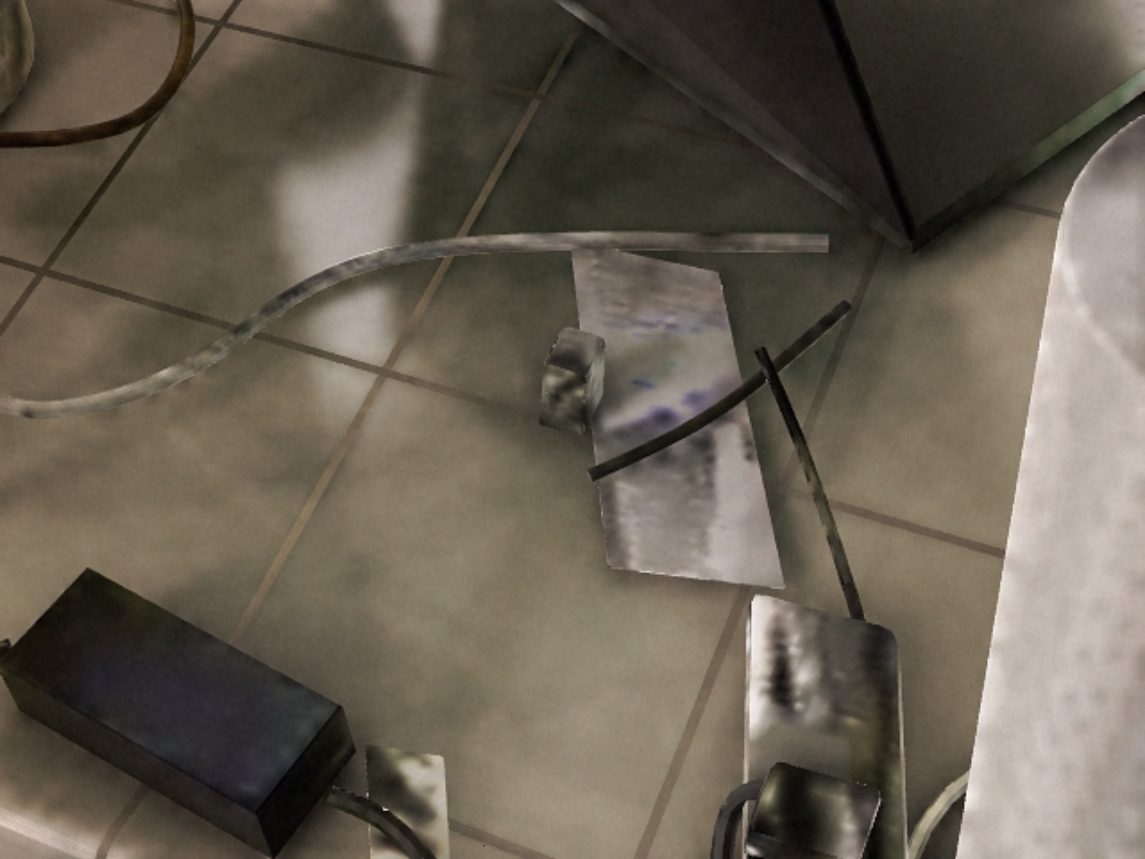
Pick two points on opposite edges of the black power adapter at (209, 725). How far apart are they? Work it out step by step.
Physical span ~ 10.9 cm
Opposite edges: (34, 622), (323, 792)
Span in the image = sqrt((323 - 34)**2 + (792 - 622)**2) = 335 px
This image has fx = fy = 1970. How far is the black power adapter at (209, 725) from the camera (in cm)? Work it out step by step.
Depth = focal length * physical span / span in the image = 1970 * 10.9 / 335 = 64.1 cm
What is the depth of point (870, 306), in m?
0.713
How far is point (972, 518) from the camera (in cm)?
65.0
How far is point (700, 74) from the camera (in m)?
0.758
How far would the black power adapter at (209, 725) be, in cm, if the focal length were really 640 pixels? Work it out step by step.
Depth = focal length * physical span / span in the image = 640 * 10.9 / 335 = 20.8 cm
